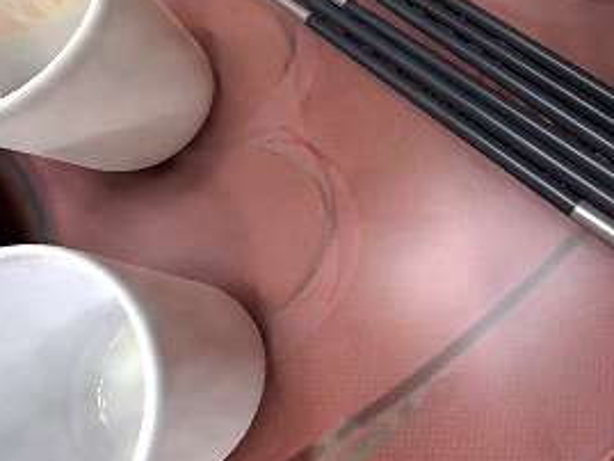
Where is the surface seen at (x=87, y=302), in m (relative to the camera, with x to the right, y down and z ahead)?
(-0.058, 0.019, 0.180)

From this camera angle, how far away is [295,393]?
0.180 meters

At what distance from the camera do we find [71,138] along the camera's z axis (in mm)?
172

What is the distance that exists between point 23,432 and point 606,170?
0.192 m

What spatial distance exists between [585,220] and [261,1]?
0.162m

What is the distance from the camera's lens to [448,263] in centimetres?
16.6

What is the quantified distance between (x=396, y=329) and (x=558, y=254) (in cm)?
6.2

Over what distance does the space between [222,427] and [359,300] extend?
0.054m

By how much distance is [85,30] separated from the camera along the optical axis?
0.145 m

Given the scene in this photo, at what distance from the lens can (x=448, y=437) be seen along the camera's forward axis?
15.8 centimetres

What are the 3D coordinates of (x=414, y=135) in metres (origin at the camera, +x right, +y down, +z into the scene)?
(0.043, -0.037, 0.178)

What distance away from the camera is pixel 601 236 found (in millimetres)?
140

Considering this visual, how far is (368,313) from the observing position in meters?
0.174

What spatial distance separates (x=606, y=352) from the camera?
14.1 cm

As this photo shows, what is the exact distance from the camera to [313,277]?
0.604 feet

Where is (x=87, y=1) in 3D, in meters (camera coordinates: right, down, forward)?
(-0.072, -0.087, 0.204)
